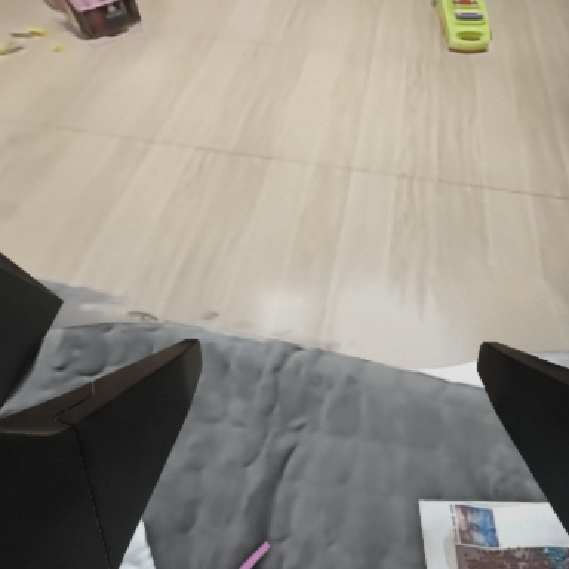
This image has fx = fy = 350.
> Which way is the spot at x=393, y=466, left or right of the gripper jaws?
right
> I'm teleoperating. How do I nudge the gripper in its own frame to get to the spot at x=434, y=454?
right 11.8cm, down 21.9cm and forward 18.7cm
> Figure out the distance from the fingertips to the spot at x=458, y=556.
31.2cm
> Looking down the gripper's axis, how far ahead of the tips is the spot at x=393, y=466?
17.6cm
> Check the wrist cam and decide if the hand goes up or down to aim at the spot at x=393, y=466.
down
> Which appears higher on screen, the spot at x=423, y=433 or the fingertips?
the fingertips
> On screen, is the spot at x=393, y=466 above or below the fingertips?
below
